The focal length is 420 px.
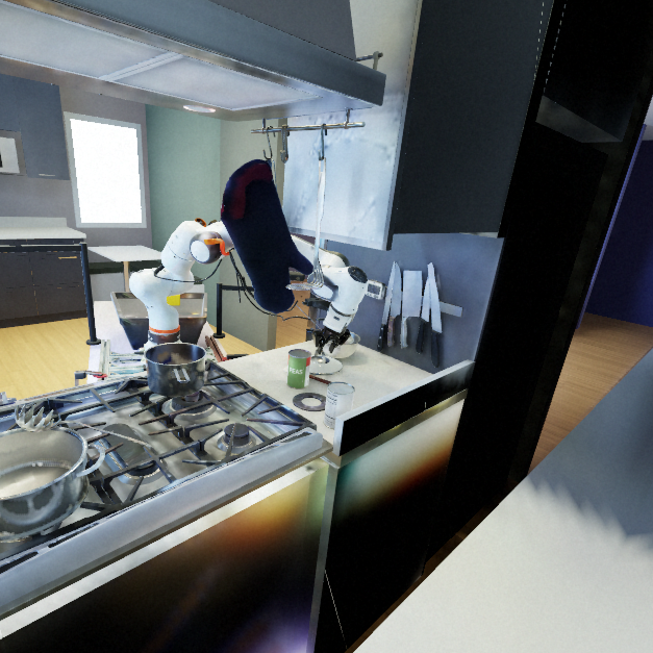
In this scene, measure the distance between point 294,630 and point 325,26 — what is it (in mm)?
1421

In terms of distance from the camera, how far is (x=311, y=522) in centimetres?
105.7

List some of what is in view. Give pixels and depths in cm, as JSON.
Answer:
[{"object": "oven mitt", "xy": [275, 249], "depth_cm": 105.4}, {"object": "silver saucepan", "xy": [178, 368], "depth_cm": 108.3}, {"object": "knives", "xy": [435, 308], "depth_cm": 152.4}]

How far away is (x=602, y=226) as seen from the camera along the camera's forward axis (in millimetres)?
2042

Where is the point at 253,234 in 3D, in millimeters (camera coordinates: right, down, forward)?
(-182, -223, 1034)

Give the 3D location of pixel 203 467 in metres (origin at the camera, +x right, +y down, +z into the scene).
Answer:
(-0.294, 0.337, 0.958)

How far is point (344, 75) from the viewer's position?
2.287 feet

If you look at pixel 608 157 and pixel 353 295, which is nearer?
pixel 353 295

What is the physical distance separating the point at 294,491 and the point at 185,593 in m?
0.30

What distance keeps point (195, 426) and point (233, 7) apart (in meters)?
0.81

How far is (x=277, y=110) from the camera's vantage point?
2.928ft

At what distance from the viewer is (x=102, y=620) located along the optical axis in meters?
0.67

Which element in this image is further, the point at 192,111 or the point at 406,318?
the point at 406,318

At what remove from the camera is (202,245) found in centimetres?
129.5

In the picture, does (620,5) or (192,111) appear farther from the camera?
(620,5)

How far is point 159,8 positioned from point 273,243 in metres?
0.59

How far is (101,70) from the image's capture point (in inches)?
26.36

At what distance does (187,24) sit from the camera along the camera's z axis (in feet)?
1.65
